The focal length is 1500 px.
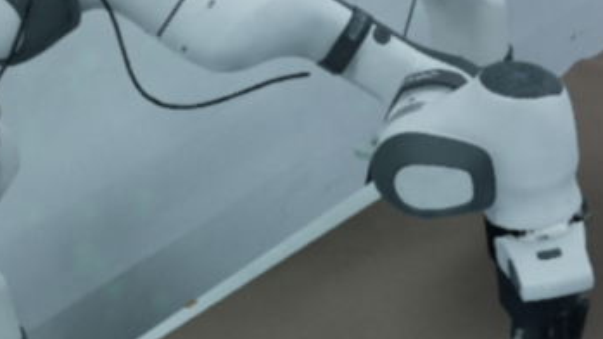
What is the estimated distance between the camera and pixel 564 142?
128.7 cm

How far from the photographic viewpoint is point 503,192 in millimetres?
1307

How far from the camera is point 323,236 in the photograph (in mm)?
1817

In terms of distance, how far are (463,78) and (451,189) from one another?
0.408 feet

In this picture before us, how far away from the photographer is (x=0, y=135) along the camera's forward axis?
62.12 inches

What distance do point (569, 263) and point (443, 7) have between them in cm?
78.9

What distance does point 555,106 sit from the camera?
1.273 m

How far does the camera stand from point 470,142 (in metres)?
1.292

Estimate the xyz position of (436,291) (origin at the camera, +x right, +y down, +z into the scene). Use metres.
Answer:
(0.151, 0.136, 1.676)

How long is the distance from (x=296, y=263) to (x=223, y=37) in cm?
54.2

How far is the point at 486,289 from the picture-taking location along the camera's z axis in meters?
1.664

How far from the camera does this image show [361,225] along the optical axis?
1.824m

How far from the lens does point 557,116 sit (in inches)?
50.20

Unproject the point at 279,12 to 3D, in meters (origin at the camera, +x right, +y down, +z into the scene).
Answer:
(-0.019, -0.135, 1.303)

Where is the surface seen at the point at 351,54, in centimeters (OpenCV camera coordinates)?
(4.6, -10.6, 138.7)

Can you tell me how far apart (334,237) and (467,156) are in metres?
0.541
